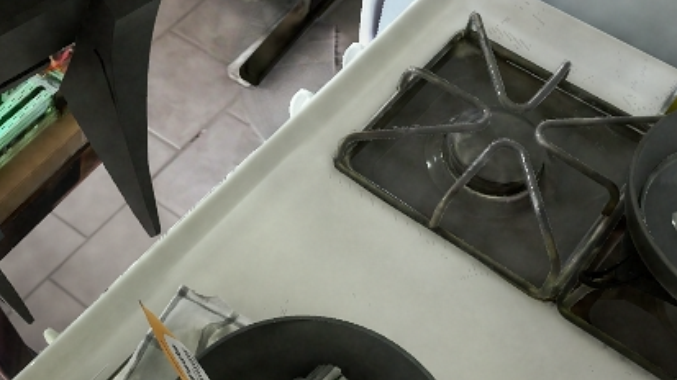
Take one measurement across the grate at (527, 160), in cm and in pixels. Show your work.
Physical size ≈ 21.7 cm
Edge pixels: (398, 80), (614, 215)
Size in pixels = √((614 - 398)² + (215 - 80)²) = 255 px
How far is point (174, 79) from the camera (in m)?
1.904
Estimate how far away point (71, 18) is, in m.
0.243
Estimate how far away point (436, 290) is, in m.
0.562
